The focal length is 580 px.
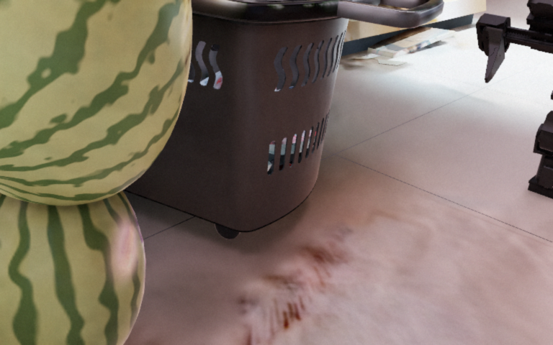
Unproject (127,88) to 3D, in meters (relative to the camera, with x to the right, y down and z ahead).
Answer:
(-0.106, -0.060, 0.415)

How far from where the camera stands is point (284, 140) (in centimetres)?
87.3

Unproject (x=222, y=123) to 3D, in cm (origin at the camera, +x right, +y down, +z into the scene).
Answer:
(-7.3, -6.6, 78.9)

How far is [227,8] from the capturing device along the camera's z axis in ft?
2.168

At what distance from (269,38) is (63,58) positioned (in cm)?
39.9

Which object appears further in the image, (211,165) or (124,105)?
(211,165)

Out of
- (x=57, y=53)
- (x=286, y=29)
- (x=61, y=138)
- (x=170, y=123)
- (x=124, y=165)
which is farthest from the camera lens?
(x=286, y=29)

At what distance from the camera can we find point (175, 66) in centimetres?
46.8

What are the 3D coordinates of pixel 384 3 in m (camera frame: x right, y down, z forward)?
(0.153, -0.239, 0.827)

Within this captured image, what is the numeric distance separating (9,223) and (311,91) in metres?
0.461

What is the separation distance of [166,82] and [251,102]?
307 millimetres

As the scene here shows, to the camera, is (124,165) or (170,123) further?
(170,123)

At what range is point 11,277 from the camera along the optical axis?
49.9 cm

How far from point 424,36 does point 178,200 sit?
1617 millimetres

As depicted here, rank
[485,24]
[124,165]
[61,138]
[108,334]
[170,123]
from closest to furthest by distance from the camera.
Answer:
[61,138] → [124,165] → [170,123] → [108,334] → [485,24]

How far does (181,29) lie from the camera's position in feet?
1.498

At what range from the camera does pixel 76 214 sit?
0.521 metres

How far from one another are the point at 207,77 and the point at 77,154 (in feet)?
2.349

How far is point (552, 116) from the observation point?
1.086m

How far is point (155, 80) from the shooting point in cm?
44.3

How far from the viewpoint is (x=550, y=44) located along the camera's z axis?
2.640 feet

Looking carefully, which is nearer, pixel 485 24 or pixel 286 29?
pixel 286 29

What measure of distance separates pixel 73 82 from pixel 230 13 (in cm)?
32.1
